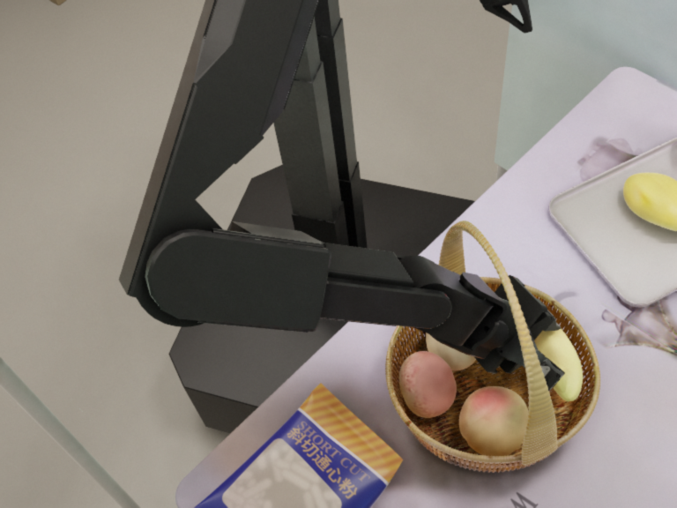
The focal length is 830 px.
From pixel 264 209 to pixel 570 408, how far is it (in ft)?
3.36

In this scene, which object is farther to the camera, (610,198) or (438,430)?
(610,198)

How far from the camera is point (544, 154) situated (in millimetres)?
1288

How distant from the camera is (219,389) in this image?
1663 millimetres

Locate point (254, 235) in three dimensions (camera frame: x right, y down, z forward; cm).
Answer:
(-7.6, -1.7, 75.0)

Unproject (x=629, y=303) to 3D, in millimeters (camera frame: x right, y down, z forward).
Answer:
(395, 68, 1120)

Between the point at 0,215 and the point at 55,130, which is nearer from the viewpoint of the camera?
the point at 0,215

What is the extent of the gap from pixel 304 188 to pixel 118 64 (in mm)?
1440

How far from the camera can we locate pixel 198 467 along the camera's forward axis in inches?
41.39

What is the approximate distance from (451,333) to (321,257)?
203 millimetres

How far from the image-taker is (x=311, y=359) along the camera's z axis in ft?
3.69

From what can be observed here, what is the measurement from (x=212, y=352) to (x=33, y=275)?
2.331 feet

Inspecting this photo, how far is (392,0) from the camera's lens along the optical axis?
2.64 meters

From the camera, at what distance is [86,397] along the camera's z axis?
6.381 ft

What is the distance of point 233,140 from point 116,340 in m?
1.40

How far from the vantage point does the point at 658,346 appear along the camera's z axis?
1.09 m

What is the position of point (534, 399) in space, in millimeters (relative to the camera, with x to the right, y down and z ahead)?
(197, 147, 831)

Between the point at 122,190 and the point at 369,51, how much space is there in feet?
2.80

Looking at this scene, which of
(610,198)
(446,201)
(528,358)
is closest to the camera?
(528,358)

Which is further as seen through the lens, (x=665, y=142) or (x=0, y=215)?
(x=0, y=215)

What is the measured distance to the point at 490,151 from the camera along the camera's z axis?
2259 mm

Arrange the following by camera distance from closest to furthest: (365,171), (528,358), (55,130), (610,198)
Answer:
(528,358), (610,198), (365,171), (55,130)

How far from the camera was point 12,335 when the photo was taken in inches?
81.01
